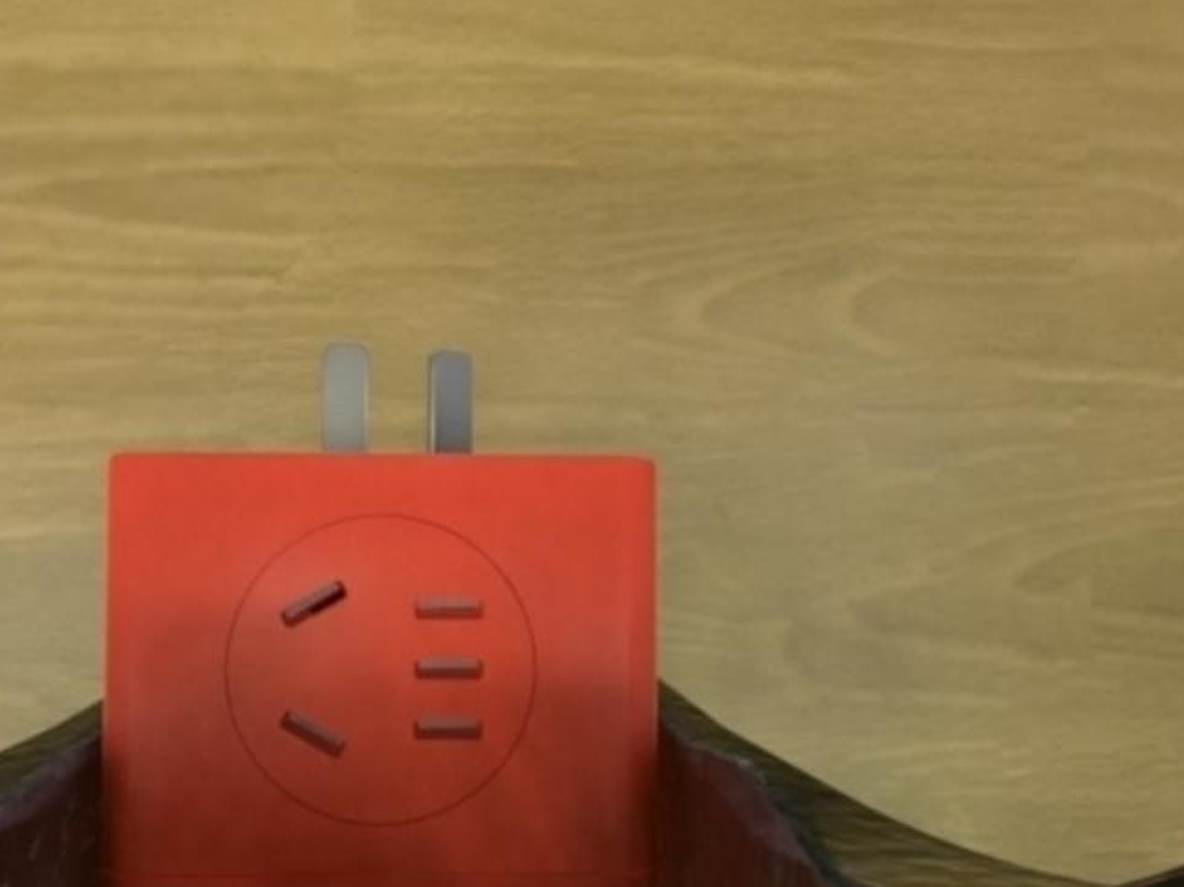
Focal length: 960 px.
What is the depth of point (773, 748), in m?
0.225
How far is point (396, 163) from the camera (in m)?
0.224
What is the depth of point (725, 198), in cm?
22.7
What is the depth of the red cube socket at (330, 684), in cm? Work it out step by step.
Physical span: about 5.8 cm
Edges: (104, 684), (656, 684)
Span in the image = 656 - 104 = 552 px
Depth = focal length * physical span / span in the image = 960 * 5.8 / 552 = 10.1 cm
